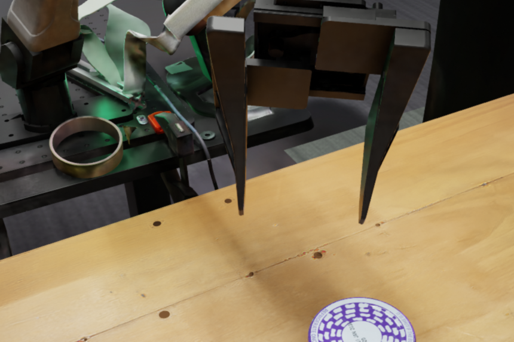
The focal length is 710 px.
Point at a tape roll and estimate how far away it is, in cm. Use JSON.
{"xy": [97, 169], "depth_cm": 82.4}
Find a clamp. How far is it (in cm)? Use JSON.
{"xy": [158, 119], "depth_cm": 89.5}
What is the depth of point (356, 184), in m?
0.80
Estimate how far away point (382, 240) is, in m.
0.71
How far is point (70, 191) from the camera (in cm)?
82.5
